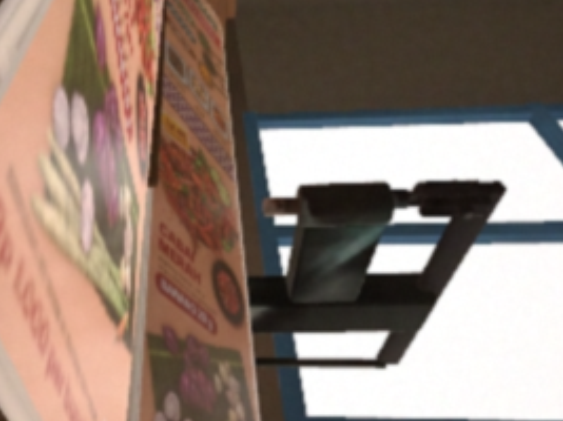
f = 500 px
the point at [230, 257]/the food menu card at pixel [24, 182] farther from lens ... The point at [230, 257]
the dark green metal press at pixel [340, 299] depth ... 584 mm
the point at [180, 203] depth ... 327 mm
the point at [205, 87] z distance from camera ... 471 mm
the point at [205, 87] → the point at [110, 219] length ... 370 mm
the point at [43, 106]/the point at [108, 388] farther from lens ... The point at [108, 388]
camera range to the point at [110, 219] ... 124 mm
the point at [83, 238] z distance from camera ... 93 mm
